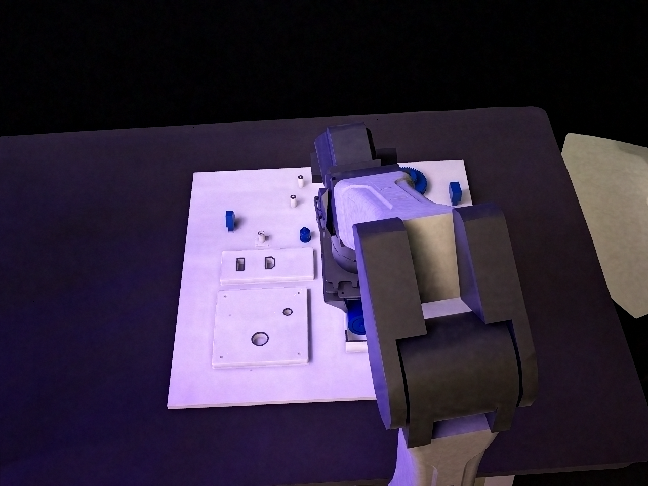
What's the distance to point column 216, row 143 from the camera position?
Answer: 1251 millimeters
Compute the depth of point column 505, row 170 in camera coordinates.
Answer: 1187 millimeters
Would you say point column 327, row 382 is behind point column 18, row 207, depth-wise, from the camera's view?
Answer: no
